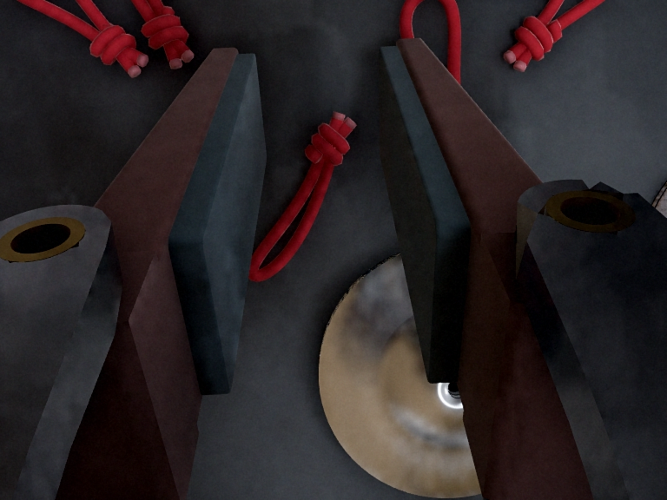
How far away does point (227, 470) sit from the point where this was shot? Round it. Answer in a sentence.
I'd say 13 cm.

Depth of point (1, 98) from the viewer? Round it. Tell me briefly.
Close to 12 cm.

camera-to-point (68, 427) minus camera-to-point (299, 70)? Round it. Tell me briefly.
Something like -9 cm.

